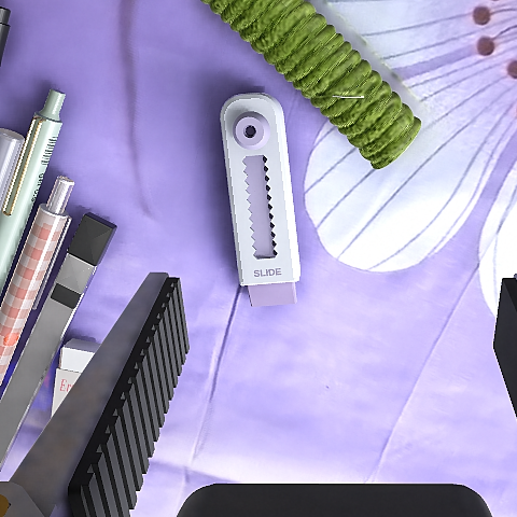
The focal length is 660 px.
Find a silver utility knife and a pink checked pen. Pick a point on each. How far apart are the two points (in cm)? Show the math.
Silver utility knife: pixel (27, 367), depth ≈ 25.6 cm
Pink checked pen: pixel (40, 266), depth ≈ 24.3 cm
Gap in the image plane ≈ 4.1 cm
Depth gap = 25.6 - 24.3 = 1.3 cm
Total distance = √(gap in the image plane² + depth gap²) = √(4.1² + 1.3²) = 4.3 cm
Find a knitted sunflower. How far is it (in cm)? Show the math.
Pixel: (297, 41)
Opposite edges: (293, 85), (342, 34)
Apparent span = √((342 - 293)² + (85 - 34)²) = 71 px
True span ≈ 2.3 cm
Distance = focal length × true span / apparent span = 660 × 2.3 / 71 = 21.4 cm
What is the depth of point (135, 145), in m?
0.24
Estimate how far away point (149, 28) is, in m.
0.23
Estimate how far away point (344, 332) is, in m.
0.26
